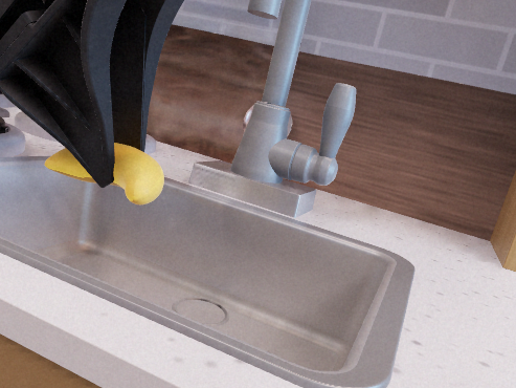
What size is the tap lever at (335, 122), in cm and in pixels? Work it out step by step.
Real size ~ 5.4 cm
Opposite edges: (327, 157), (346, 83)
Size in the image = sqrt((346 - 327)**2 + (157 - 83)**2) = 76 px
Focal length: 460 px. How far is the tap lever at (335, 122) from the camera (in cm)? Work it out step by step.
Depth = focal length * real size / size in the image = 460 * 5.4 / 76 = 32.7 cm
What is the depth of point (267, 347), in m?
0.284
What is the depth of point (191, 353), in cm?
13.7
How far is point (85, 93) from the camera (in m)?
0.240
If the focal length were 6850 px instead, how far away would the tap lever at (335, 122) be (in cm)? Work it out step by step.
Depth = focal length * real size / size in the image = 6850 * 5.4 / 76 = 486.7 cm
